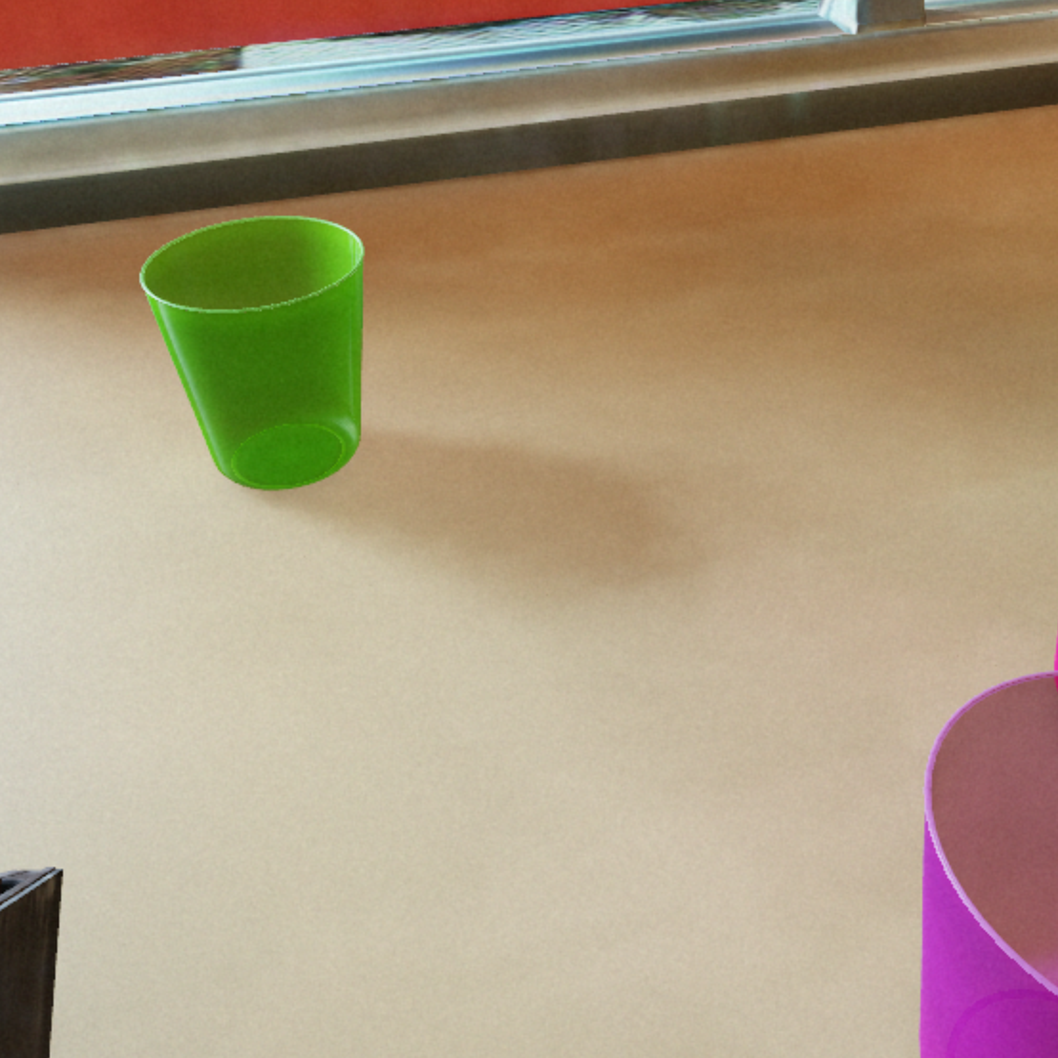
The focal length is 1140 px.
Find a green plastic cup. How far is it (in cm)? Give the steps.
Position in the image: (243, 300)
Opposite edges: (252, 217), (252, 488)
Apparent span = 488 − 217 = 271 px
Physical span ≈ 10.4 cm
Depth = focal length × physical span / apparent span = 1140 × 10.4 / 271 = 43.7 cm
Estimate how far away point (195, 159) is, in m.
0.661
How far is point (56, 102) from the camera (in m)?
0.673
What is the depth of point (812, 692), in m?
0.335
